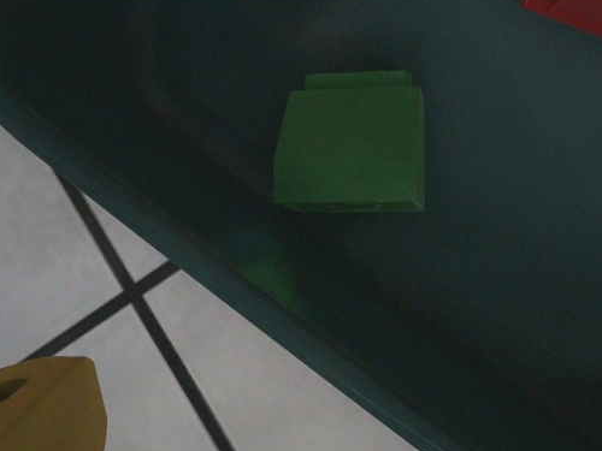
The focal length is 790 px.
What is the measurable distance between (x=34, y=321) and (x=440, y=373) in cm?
12.0

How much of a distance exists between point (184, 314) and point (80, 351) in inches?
1.27

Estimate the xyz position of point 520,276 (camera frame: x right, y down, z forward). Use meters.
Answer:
(0.054, 0.013, 0.194)

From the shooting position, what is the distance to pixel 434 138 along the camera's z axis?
20.0 cm

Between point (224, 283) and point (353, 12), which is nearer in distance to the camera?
point (224, 283)

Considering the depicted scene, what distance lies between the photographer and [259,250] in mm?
169

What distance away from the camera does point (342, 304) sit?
0.558 feet

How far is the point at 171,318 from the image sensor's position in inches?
8.53

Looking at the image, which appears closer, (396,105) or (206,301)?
(396,105)

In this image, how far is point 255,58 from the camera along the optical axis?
211 millimetres

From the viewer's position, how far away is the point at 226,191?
7.94 inches

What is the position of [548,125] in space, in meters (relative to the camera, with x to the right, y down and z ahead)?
(0.062, -0.025, 0.194)

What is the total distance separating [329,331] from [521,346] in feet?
0.225

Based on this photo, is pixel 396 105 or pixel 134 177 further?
pixel 396 105

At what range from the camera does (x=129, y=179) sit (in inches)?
6.15

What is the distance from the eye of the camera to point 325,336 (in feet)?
0.467

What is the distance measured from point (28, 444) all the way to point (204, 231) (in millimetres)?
80

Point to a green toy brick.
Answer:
[336, 138]
